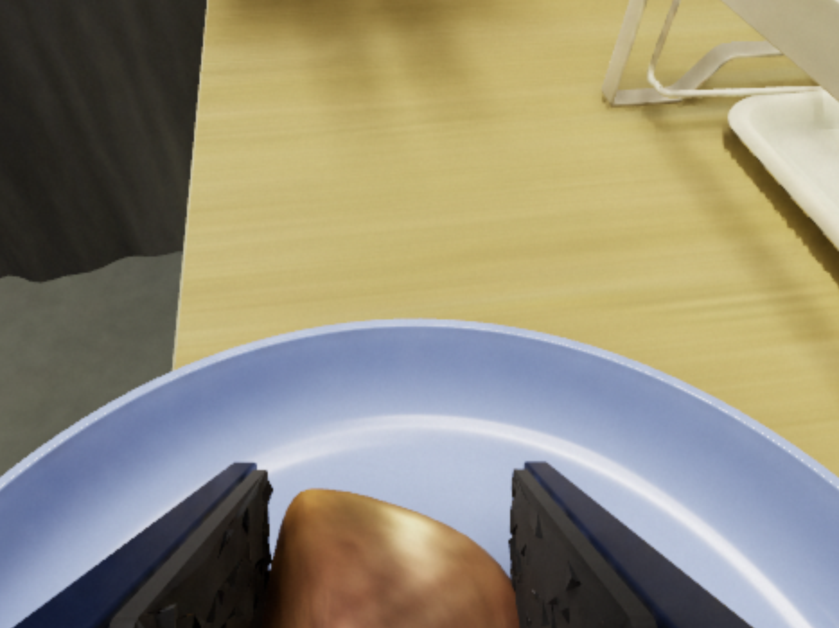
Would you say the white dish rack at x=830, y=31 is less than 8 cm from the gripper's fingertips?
nope
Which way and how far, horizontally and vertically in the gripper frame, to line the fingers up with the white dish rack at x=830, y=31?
right: 11.1 cm / up: 10.9 cm
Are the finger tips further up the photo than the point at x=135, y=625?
yep
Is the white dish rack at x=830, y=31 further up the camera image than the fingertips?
yep
